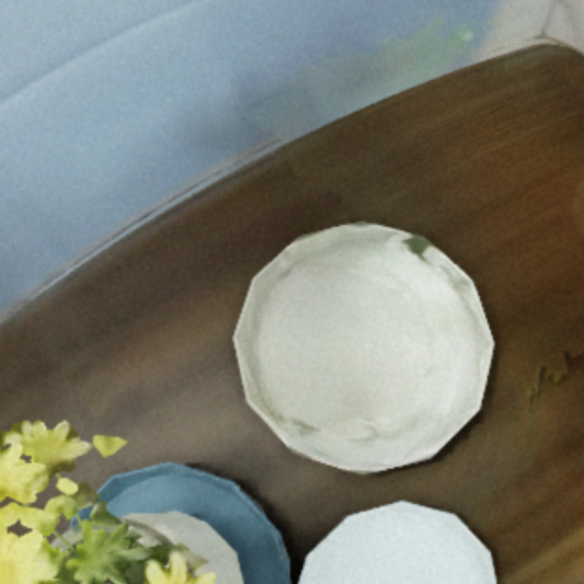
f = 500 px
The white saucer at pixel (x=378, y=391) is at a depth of 0.265 m.
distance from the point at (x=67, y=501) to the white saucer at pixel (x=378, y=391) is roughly 0.179 m
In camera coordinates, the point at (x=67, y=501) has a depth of 0.127 m.
